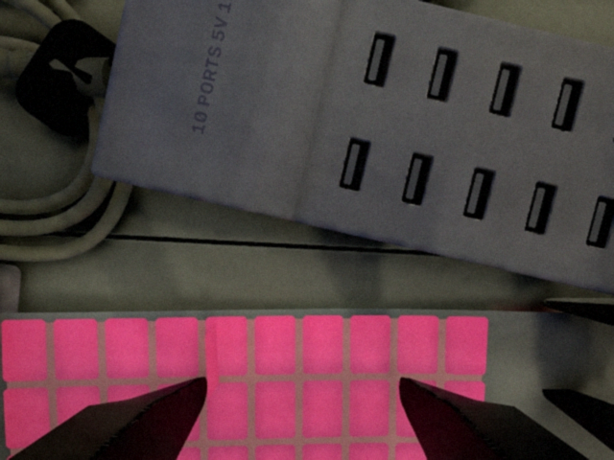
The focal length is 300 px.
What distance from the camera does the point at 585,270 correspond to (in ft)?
0.252

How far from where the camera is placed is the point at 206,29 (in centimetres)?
6.3

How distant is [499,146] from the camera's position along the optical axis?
0.248 feet

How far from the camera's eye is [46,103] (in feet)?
0.260

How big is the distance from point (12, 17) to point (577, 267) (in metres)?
0.178

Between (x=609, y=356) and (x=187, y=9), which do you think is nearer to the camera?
(x=187, y=9)

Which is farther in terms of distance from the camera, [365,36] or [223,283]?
[223,283]

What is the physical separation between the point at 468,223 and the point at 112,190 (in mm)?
106

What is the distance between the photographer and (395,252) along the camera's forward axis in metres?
0.100

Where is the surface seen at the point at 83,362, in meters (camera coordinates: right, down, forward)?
(-0.068, 0.041, 0.093)

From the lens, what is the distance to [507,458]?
0.144 ft

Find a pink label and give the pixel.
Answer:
[213,373]

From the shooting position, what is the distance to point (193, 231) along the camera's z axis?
98mm

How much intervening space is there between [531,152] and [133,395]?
0.132 m

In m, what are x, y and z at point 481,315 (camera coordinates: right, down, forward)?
(0.055, 0.027, 0.096)

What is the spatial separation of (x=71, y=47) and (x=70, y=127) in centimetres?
2.1

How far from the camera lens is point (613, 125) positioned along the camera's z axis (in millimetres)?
75
